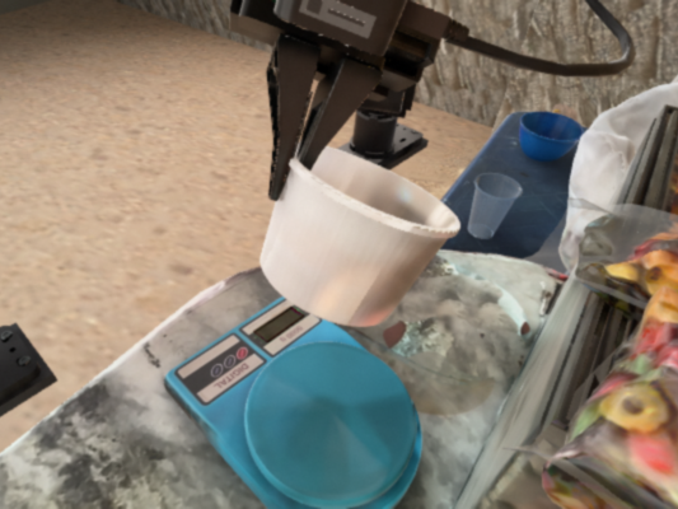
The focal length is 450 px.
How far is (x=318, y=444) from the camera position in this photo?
32.4 cm

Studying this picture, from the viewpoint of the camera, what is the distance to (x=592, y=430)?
0.147 metres

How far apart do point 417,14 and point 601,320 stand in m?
0.153

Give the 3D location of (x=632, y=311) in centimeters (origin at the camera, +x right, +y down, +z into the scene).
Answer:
(12.7, 2.5, 20.4)

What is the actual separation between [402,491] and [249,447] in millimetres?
113

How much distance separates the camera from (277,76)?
0.218m

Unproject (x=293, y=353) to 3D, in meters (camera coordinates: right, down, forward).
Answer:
(-0.039, 0.084, 0.379)

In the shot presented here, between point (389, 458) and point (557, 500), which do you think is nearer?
point (557, 500)

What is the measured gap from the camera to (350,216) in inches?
8.52

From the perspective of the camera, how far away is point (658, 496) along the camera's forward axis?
13.1cm

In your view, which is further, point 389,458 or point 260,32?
point 389,458

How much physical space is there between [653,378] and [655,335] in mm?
24

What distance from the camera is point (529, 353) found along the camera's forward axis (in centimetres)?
44.6

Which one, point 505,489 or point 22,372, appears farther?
point 22,372

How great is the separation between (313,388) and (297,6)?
282 mm

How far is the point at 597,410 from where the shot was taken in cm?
15.3

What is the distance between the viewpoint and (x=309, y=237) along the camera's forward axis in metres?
0.230
